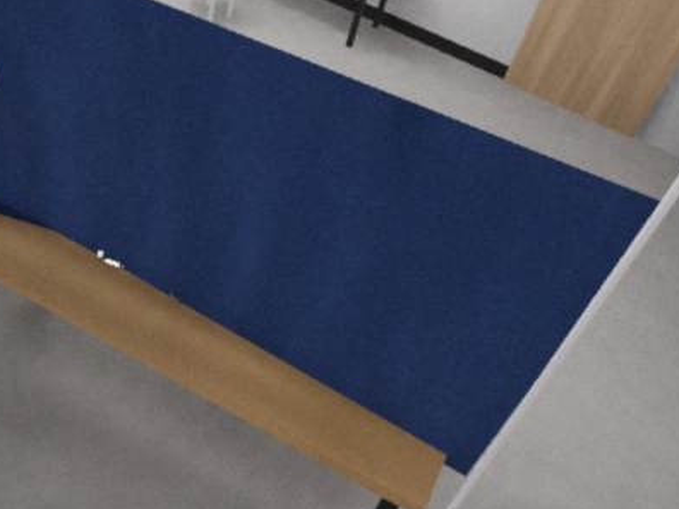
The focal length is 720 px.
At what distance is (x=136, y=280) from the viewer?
4.762 ft

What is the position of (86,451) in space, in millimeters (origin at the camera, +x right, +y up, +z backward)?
(-697, -542, -1949)

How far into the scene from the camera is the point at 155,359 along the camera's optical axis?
4.323 ft

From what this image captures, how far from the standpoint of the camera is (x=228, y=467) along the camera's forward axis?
2.034m

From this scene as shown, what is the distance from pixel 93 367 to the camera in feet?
7.100

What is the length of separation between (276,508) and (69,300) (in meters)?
0.934

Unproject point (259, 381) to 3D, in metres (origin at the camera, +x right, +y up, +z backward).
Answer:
(-0.153, -0.239, -1.341)

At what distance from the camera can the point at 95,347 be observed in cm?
222.4

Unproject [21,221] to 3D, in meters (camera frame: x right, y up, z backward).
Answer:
(-0.664, 0.066, -1.487)

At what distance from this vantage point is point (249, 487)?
6.570 feet

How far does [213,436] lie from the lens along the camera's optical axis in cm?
209.7

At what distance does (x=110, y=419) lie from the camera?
204.6 centimetres

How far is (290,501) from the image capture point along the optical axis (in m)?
2.005

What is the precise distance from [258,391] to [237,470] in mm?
811
